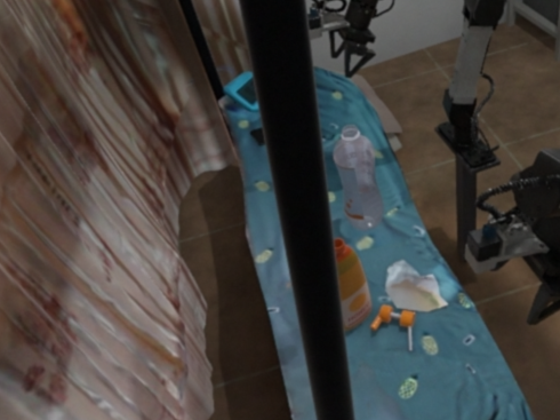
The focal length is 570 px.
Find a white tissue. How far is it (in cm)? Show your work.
Pixel: (417, 293)
Edges: (391, 298), (434, 277)
Size in pixels = √((434 − 391)² + (298 − 277)²) = 48 px
Actual size ≈ 10.1 cm
Distance = focal length × actual size ÷ size in pixels = 570 × 10.1 ÷ 48 = 119.9 cm
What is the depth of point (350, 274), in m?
1.027
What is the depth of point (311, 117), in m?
0.313
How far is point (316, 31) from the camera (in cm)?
118.0
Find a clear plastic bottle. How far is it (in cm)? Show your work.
Pixel: (369, 213)
Edges: (341, 180), (374, 174)
Size in pixels = √((374 − 341)² + (180 − 174)²) = 34 px
Actual size ≈ 7.1 cm
Distance = focal length × actual size ÷ size in pixels = 570 × 7.1 ÷ 34 = 119.0 cm
